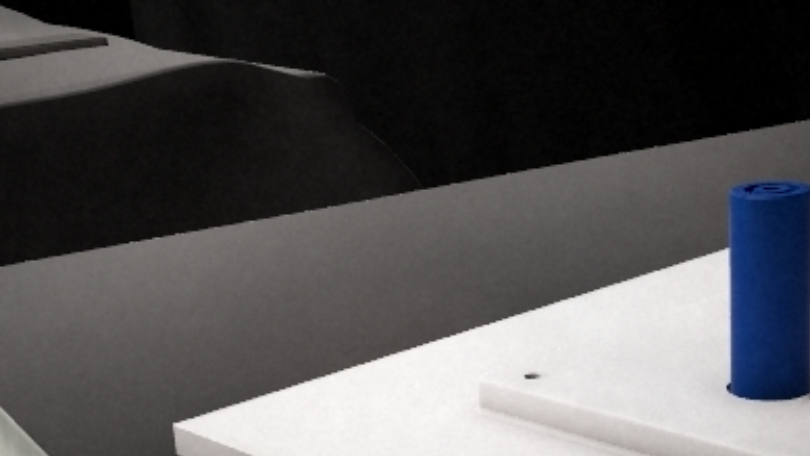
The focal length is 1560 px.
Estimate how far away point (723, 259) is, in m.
0.455
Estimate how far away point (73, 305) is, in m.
0.491
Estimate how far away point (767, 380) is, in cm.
31.1
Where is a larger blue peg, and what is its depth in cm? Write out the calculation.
Location: (761, 223)
Edges: (771, 181), (771, 401)
Size in pixels = 401 - 181 = 220 px
Actual size ≈ 4.4 cm
Depth = focal length · actual size / size in pixels = 1560 · 4.4 / 220 = 31.2 cm
